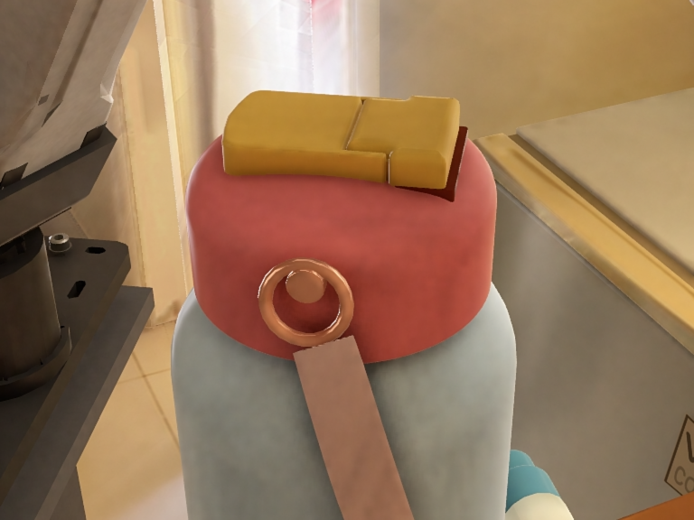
the point at (43,431) depth:
55.4 centimetres
the point at (51,328) depth (from camera):
53.5 centimetres
depth to the point at (445,467):
27.5 centimetres
the point at (482,423) camera distance:
27.8 centimetres
distance camera to the point at (267,311):
24.9 centimetres
sensor-to-point at (425,397) distance:
26.6 centimetres
distance from camera to the point at (221,439):
27.4 centimetres
